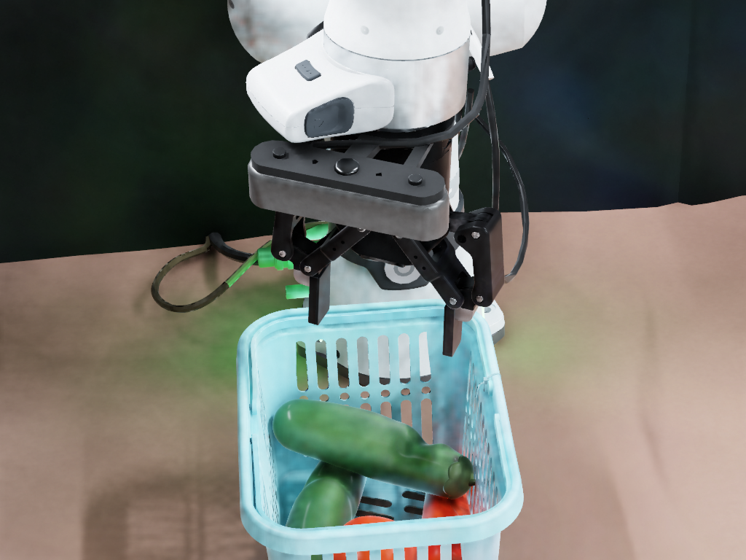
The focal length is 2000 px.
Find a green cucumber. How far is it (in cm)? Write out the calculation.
Position in the image: (320, 424)
Edge pixels: (365, 476), (386, 416)
Size in pixels = sqrt((386 - 365)^2 + (476 - 416)^2) = 64 px
Real size ≈ 5.1 cm
Depth = focal length * real size / size in pixels = 2000 * 5.1 / 64 = 159.4 cm
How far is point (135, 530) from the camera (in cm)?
160.9
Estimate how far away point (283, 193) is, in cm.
117.0
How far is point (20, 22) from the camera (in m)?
1.817
